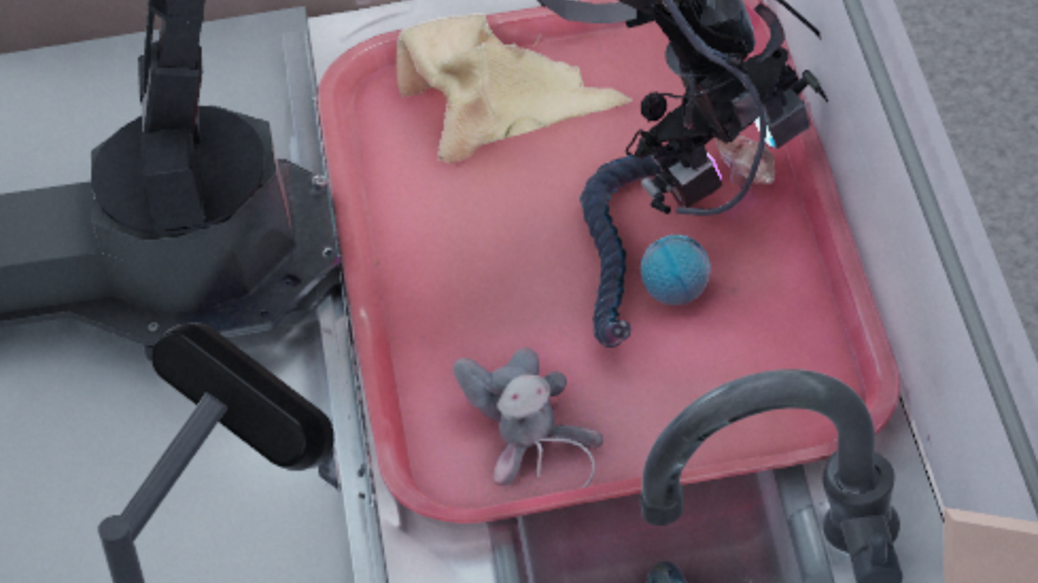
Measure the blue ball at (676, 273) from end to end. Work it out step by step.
Actual size ~ 4.0 cm
Edge pixels: (676, 235), (676, 304)
Size in the image = 304 - 235 = 69 px
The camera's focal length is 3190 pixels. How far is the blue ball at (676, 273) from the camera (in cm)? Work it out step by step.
Depth = focal length * actual size / size in the image = 3190 * 4.0 / 69 = 184.9 cm
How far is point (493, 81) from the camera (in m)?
2.012
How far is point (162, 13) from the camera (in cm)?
177.3
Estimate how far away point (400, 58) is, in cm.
202.8
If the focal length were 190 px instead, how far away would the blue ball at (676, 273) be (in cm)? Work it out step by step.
Depth = focal length * actual size / size in the image = 190 * 4.0 / 69 = 11.0 cm
